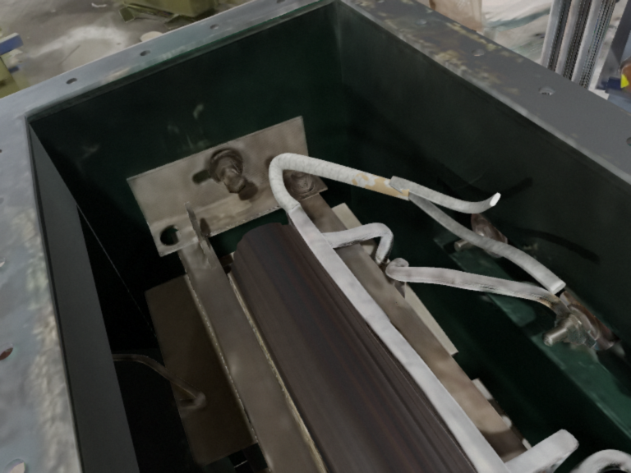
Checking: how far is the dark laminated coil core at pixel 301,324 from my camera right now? Maybe 39.5 cm.
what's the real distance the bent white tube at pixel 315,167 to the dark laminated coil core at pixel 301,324 They're about 14.0 cm apart.
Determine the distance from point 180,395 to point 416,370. Roughly 23.9 cm.
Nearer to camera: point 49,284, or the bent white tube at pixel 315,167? Point 49,284.
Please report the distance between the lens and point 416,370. Estimated at 34.1 cm.
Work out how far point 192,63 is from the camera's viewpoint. The camera is 45.7 cm from point 192,63.
